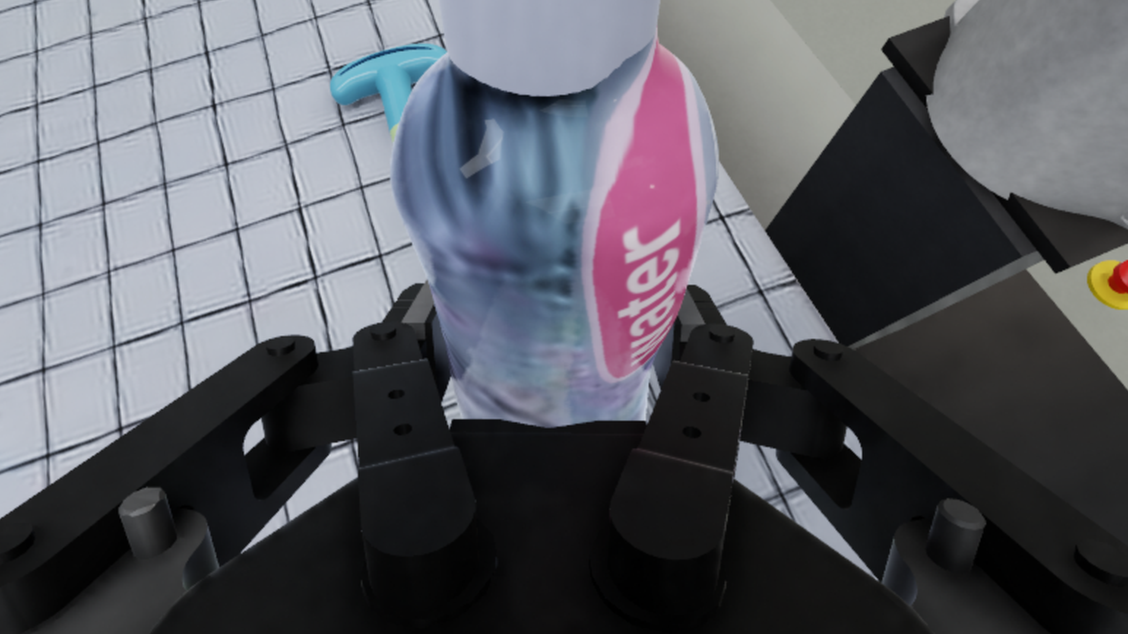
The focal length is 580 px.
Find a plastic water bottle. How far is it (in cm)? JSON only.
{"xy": [596, 178], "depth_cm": 7.9}
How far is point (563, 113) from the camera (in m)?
0.077
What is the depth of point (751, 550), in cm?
6.7
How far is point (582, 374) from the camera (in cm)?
11.4
